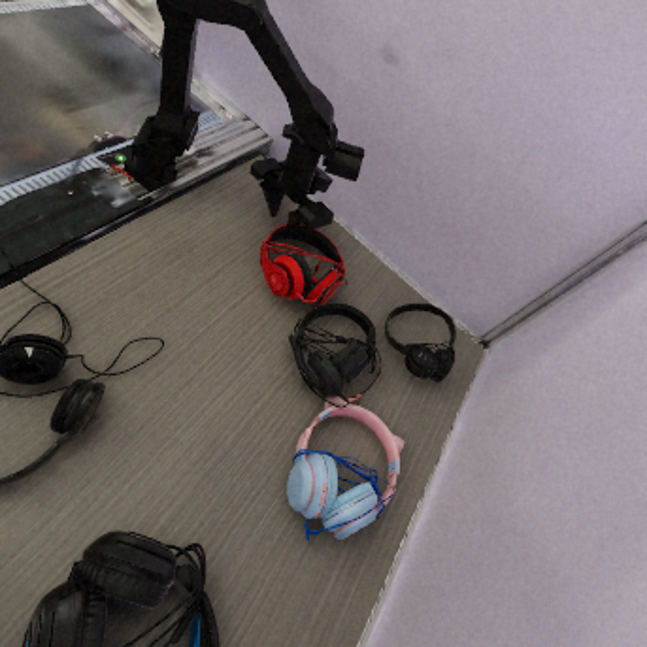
### Distance of the red headphones at <289, 280> from camera < 50 cm?
(A) No
(B) Yes
(A) No

### Please verify whether the lens is less than 70 cm from the black headphones at <61, 621>.
(A) Yes
(B) No
(A) Yes

### What depth would a depth sensor at the camera report for the spot at <159, 283>?
(A) 307.1 cm
(B) 43.6 cm
(C) 83.6 cm
(D) 160.3 cm
(C) 83.6 cm

### camera to the spot at <259, 215> distance pls
(A) 98.2 cm
(B) 56.2 cm
(A) 98.2 cm

